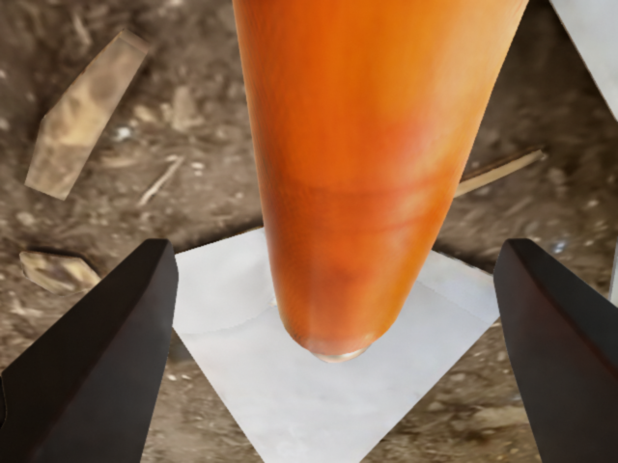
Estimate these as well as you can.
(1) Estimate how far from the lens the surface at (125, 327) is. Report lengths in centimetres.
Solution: 7.1 cm
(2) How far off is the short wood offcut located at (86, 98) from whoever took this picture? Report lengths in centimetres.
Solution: 12.1 cm
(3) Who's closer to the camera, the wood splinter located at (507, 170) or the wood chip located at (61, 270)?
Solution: The wood splinter
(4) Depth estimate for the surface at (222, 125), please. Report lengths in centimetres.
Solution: 13.6 cm
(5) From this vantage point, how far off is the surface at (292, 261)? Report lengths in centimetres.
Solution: 7.3 cm
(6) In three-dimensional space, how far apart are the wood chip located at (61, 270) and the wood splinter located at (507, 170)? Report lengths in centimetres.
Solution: 14.4 cm
